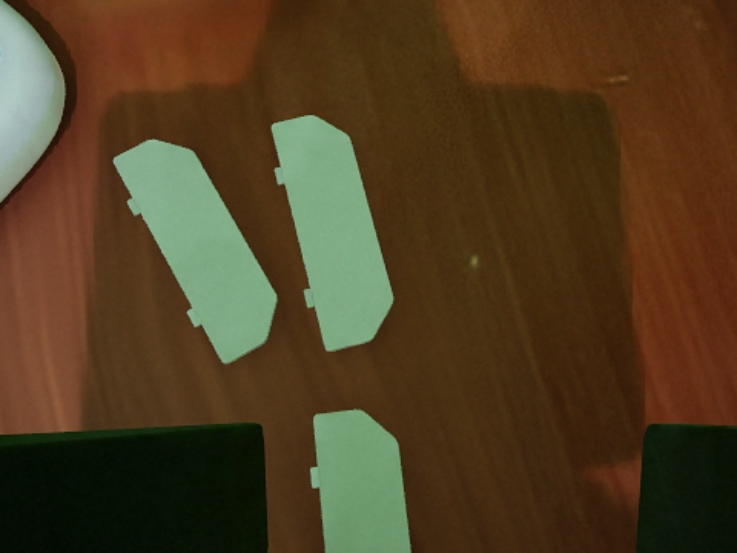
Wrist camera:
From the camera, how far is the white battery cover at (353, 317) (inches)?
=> 6.9
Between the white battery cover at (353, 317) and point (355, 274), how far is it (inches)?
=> 0.4
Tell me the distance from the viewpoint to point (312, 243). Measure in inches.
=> 7.1
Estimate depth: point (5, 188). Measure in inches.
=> 7.1
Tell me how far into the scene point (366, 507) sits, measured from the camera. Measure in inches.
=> 6.5
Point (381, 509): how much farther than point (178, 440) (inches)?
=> 4.5
